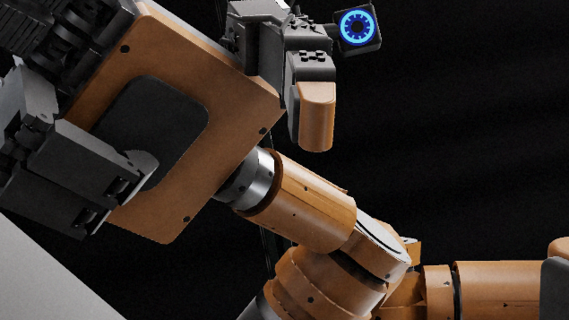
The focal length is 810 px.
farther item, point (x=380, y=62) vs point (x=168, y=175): point (x=380, y=62)
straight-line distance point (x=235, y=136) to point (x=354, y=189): 4 feet
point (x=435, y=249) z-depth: 5 feet
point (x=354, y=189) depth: 5 feet
